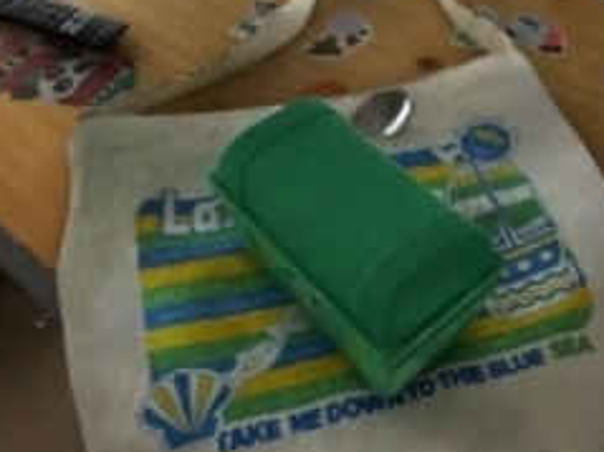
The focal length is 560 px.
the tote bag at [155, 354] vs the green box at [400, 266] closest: The green box
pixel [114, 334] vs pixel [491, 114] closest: Pixel [114, 334]
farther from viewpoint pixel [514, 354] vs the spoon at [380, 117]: The spoon at [380, 117]
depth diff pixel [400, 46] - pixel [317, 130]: 20.9 cm
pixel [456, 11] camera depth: 47.8 cm
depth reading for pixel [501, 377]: 28.9 cm
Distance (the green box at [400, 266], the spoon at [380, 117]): 21.8 cm
